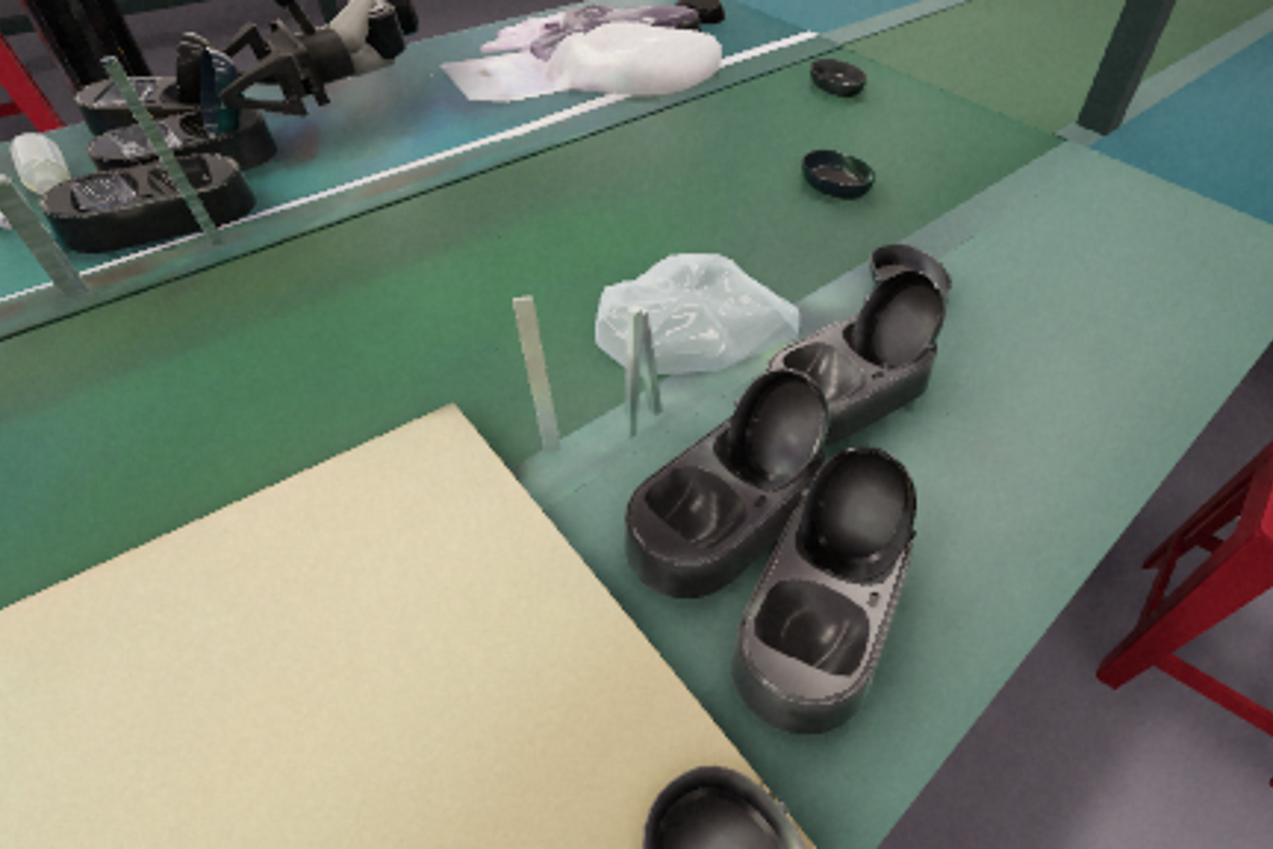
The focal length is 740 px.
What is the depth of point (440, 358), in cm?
67.9
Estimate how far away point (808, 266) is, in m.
0.818
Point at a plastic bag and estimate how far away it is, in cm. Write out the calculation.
Position in the image: (693, 337)
Endpoints: (598, 313), (797, 313)
Size in pixels = 797 - 598 = 199 px
True size ≈ 18.8 cm
Depth = focal length × true size / size in pixels = 740 × 18.8 / 199 = 69.9 cm
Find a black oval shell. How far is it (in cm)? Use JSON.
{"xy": [823, 166], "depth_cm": 96.6}
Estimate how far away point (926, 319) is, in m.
0.665
